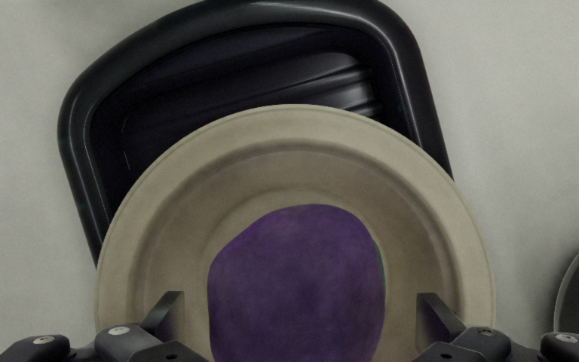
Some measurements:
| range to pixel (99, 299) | 6.7 inches |
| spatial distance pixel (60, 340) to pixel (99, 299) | 2.4 inches |
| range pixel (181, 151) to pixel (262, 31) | 2.3 inches |
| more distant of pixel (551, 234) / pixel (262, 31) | pixel (551, 234) |
